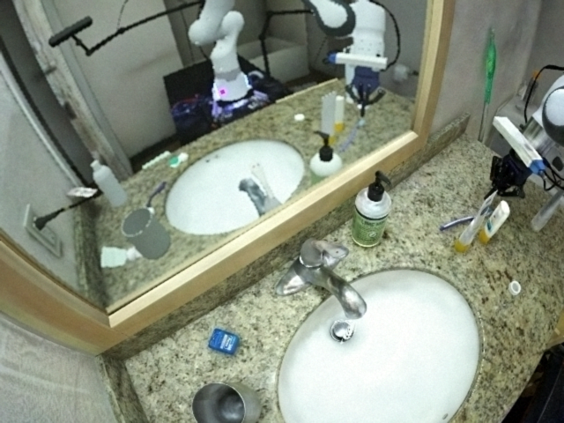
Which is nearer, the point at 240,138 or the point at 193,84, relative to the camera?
the point at 193,84

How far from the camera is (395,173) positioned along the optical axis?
587 millimetres

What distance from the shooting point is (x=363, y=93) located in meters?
0.38

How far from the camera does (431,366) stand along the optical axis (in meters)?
0.46

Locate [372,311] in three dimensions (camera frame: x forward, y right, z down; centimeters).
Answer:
(59.1, 21.7, 24.1)

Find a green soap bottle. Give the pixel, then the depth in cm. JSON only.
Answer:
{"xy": [371, 221], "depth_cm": 46.5}

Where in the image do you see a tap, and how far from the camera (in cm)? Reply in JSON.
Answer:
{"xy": [295, 273], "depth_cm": 50.0}

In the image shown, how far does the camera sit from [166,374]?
41.2 centimetres

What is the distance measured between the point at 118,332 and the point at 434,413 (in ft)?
1.97

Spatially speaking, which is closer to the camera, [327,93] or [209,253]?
[327,93]

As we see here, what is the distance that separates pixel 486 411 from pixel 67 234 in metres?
0.70

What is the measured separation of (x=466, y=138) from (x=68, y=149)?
100.0 centimetres

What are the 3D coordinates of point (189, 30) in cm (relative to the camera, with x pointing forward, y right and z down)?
(19.3, -8.3, -16.2)

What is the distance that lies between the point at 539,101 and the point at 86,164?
2.14m

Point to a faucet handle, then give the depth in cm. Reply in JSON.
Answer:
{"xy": [314, 256], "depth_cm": 44.1}

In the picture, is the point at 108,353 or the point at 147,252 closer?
the point at 147,252

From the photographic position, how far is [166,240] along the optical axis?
335mm

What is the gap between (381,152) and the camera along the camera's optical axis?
51.0 cm

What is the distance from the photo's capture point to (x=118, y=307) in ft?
1.16

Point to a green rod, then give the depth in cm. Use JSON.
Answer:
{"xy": [492, 47], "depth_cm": 50.4}

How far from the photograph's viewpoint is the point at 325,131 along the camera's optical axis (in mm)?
384
